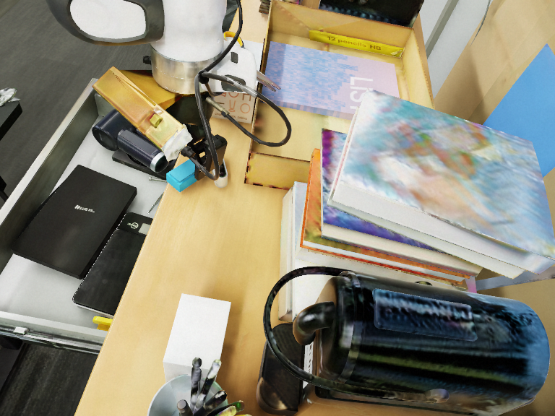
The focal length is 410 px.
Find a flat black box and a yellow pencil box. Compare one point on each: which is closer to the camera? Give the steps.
Flat black box: pixel (66, 215), depth ≈ 73.5 cm
Yellow pencil box: pixel (344, 42), depth ≈ 100.0 cm
Compare the depths: 73.5 < 100.0
Closer: flat black box
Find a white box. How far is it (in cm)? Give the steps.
Pixel: (193, 316)
Edges: (188, 374), (204, 297)
Apparent size = sqrt((204 - 188)^2 + (374 - 297)^2) = 79 px
Actual size ≈ 7.8 cm
Distance = focal length * actual size / apparent size = 410 * 7.8 / 79 = 40.5 cm
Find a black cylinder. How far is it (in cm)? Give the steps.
Pixel: (360, 331)
Edges: (266, 340), (548, 340)
Apparent size = 548 - 266 = 282 px
Actual size ≈ 25.3 cm
Distance = focal length * actual size / apparent size = 410 * 25.3 / 282 = 36.8 cm
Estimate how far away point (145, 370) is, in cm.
50.1
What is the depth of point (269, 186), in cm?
70.5
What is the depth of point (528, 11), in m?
1.184
